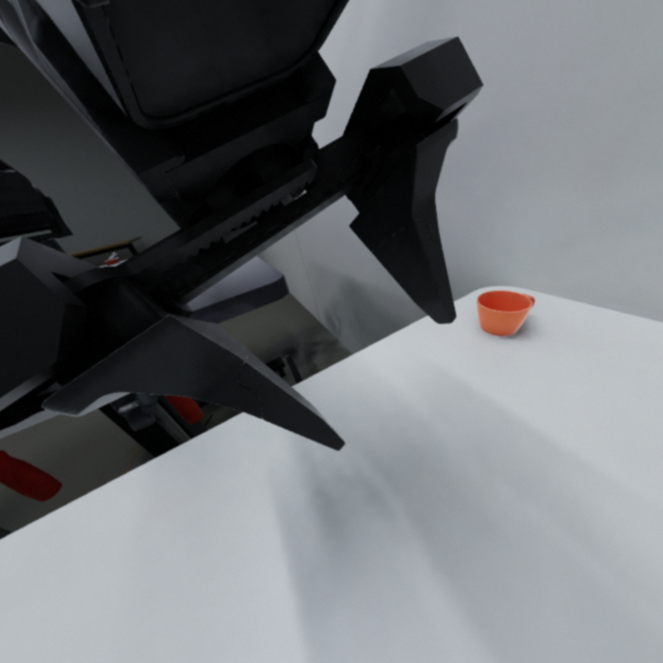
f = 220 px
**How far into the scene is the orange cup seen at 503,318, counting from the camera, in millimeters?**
About 258 millimetres

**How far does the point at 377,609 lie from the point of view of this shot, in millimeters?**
About 134 millimetres

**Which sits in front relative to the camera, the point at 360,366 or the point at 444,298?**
The point at 444,298

